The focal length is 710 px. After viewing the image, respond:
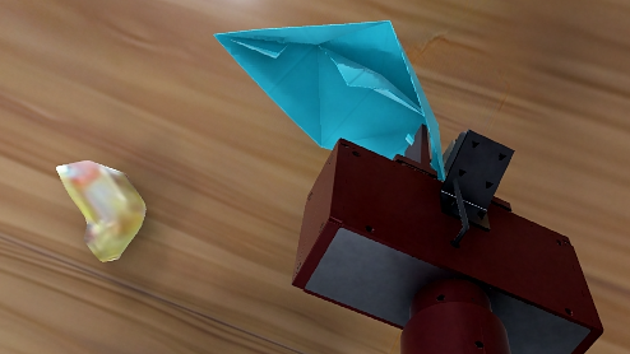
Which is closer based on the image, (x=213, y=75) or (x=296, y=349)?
(x=296, y=349)

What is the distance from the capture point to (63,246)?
0.580 metres

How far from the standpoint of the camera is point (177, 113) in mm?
597

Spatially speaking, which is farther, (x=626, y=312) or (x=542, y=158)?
(x=542, y=158)

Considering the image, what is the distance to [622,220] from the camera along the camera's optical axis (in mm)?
521

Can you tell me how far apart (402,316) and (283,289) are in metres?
0.226

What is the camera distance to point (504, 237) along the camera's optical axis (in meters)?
0.355

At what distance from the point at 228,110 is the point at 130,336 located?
19.3 cm

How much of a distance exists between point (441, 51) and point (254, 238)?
0.703 ft

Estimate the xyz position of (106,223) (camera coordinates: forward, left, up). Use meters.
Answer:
(0.536, 0.152, -0.034)

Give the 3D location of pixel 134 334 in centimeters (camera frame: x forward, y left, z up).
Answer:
(55.3, 13.6, -11.9)

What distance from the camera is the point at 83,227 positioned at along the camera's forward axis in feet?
1.910

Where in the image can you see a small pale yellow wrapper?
(120, 219)

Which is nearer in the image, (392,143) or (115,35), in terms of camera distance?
(392,143)

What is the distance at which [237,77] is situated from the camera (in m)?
0.598

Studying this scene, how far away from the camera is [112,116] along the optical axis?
60.5 cm

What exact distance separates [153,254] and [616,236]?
1.163 ft

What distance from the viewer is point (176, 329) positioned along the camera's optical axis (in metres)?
0.549
